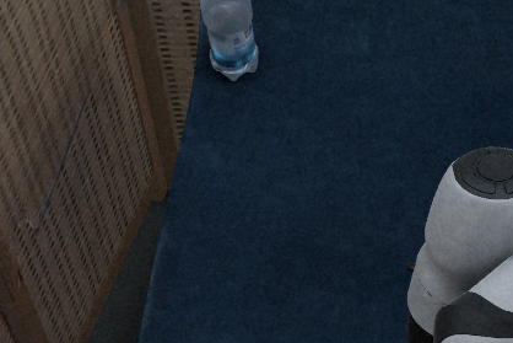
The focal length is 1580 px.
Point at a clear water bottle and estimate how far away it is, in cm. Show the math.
Position in the image: (233, 36)
Edge pixels: (207, 33), (252, 26)
Apparent span = √((252 - 207)² + (33 - 26)²) = 46 px
True span ≈ 5.6 cm
Distance = focal length × true span / apparent span = 1580 × 5.6 / 46 = 192.3 cm
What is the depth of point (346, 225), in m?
1.901
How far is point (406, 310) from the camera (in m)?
1.840
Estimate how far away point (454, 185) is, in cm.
128.0
